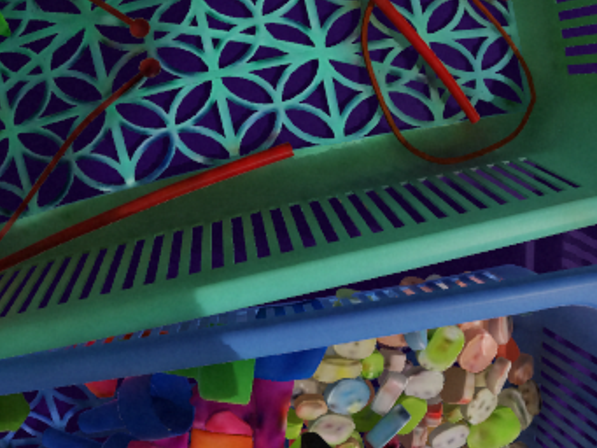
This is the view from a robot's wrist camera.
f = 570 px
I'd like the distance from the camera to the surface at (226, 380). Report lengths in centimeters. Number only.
12.8

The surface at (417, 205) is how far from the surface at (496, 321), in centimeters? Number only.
5.1

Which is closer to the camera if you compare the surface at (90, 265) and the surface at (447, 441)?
surface at (90, 265)

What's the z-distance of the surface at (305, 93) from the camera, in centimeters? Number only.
14.1

